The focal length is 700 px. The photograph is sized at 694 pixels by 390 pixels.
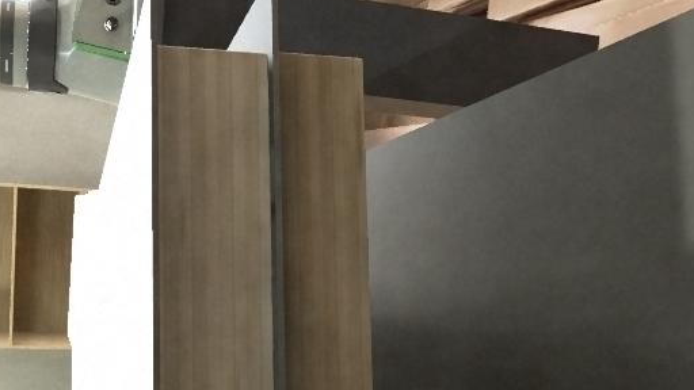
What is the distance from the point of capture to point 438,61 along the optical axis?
43.80 inches

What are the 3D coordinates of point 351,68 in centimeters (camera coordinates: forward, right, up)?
(11.8, -0.1, 1.9)

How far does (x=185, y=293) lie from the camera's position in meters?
0.09

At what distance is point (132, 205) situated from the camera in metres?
0.11

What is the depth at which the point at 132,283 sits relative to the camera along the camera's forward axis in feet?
0.35

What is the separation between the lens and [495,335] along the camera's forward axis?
0.429 feet

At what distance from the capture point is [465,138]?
0.14 metres

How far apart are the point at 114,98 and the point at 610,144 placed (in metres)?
0.90

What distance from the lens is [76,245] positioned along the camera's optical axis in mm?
1898

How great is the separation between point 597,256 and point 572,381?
1.9 cm

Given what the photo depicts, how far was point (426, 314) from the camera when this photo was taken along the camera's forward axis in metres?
0.15

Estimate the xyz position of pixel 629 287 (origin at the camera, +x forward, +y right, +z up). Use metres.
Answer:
(0.107, 0.038, -0.014)

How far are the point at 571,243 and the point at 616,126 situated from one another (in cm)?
1.8

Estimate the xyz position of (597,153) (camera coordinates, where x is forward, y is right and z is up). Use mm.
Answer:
(115, 35, 5)

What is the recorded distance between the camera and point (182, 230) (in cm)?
9.4
